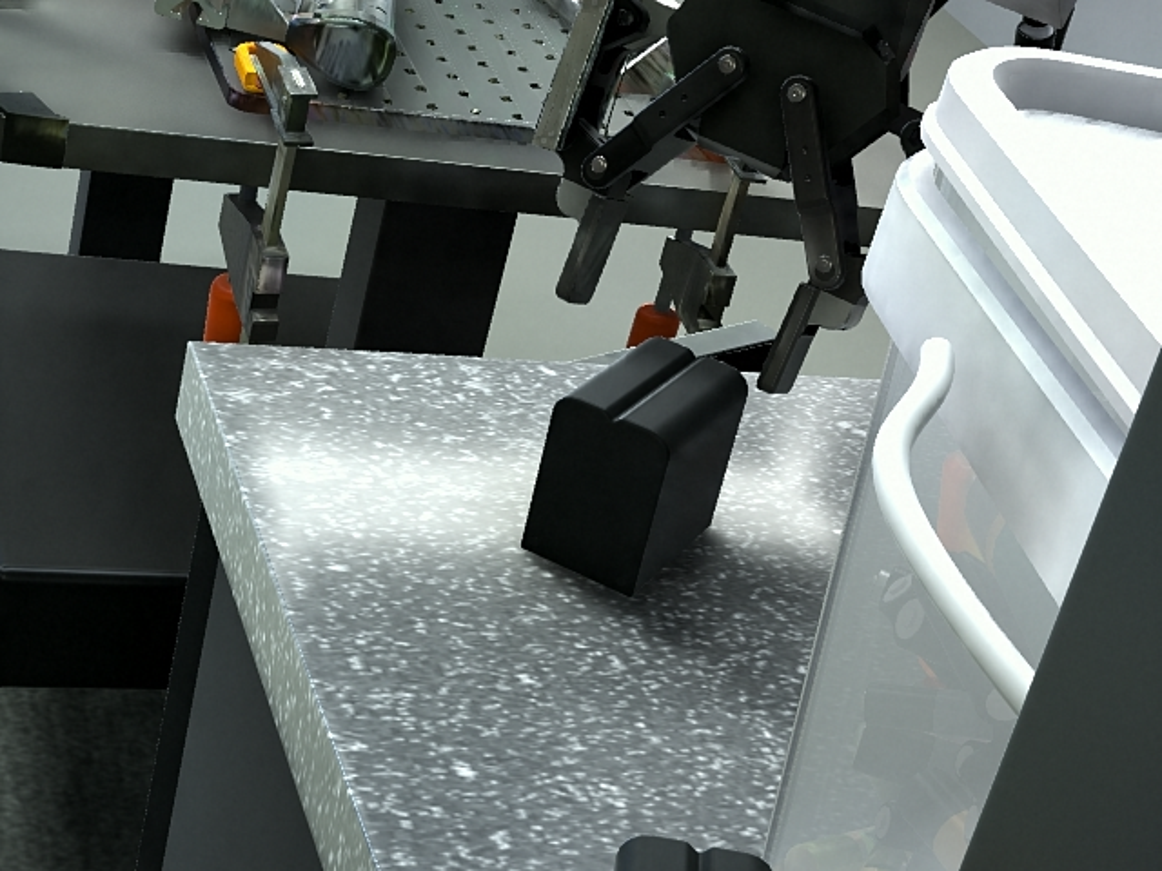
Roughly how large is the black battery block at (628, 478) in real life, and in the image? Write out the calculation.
Real size ≈ 8.8 cm
Edge pixels: (598, 584), (668, 339)
Size in the image = √((668 − 598)² + (584 − 339)²) = 255 px
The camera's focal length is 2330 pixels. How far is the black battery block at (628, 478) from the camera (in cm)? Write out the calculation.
Depth = focal length × real size / size in the image = 2330 × 8.8 / 255 = 80.4 cm
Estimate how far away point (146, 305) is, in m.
2.141
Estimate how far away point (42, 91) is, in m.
1.202
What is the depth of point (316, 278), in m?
2.279
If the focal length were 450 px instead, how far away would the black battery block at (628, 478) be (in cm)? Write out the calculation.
Depth = focal length × real size / size in the image = 450 × 8.8 / 255 = 15.5 cm
